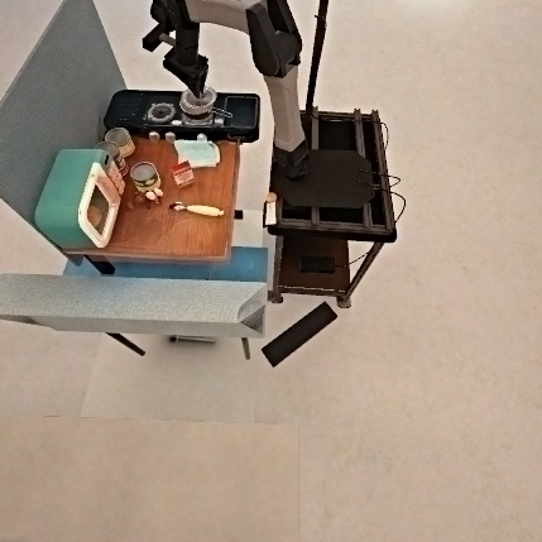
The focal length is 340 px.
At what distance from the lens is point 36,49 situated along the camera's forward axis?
2.281ft

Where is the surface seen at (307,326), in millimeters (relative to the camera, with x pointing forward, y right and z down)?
(1463, 155, 213)

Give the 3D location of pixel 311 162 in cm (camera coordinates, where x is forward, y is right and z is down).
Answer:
(94.7, 11.8, -31.7)

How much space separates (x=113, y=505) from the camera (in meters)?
0.636

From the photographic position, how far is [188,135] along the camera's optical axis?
984mm

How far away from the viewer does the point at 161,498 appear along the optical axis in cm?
64.1

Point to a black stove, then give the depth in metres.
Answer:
[139,116], 0.983 metres

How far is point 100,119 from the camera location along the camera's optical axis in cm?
99.6

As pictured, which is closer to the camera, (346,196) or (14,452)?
(14,452)

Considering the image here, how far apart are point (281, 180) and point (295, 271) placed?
1.795 feet

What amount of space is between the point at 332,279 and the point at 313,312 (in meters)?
0.177

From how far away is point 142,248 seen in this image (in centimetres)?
85.8

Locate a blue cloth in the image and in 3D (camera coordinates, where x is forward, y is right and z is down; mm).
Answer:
[192, 150], at (978, -229, -362)

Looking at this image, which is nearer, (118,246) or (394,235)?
(118,246)

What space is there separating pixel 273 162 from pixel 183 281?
45.4 centimetres

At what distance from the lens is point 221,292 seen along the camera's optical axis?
0.726 meters

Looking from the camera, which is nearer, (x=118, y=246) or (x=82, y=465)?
(x=82, y=465)

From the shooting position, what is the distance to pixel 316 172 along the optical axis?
36.75 inches

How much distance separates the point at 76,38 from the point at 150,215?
1.668 ft
